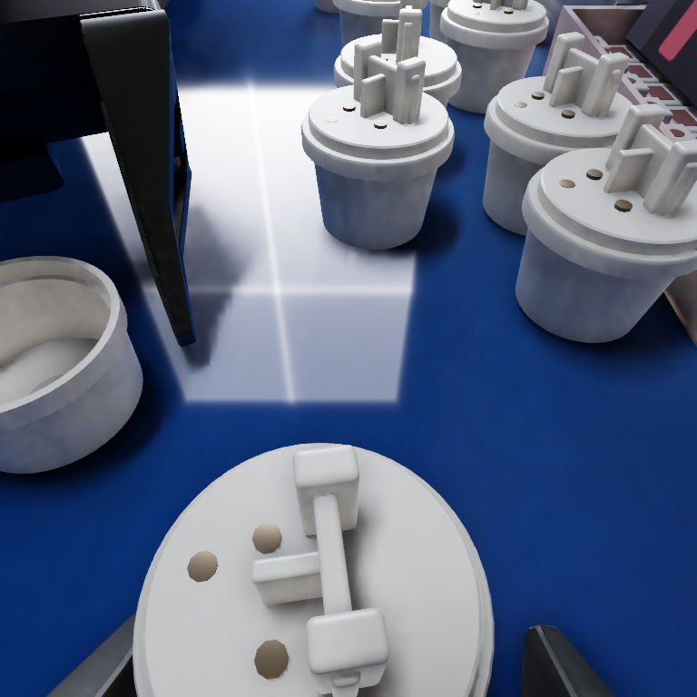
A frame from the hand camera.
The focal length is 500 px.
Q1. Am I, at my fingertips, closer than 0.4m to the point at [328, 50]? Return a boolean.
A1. true

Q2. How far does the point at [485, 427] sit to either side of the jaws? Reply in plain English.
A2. Roughly 0.035m right for the point at [485, 427].

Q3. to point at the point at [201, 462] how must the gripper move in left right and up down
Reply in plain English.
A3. Jog 0.038m left and 0.010m up.

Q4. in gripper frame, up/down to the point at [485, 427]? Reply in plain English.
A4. That's 0.014m up, gripper frame.

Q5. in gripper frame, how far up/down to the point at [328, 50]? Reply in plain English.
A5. It's 0.127m up in the gripper's frame.

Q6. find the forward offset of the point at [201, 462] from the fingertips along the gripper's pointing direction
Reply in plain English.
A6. I'd say 0.038m.

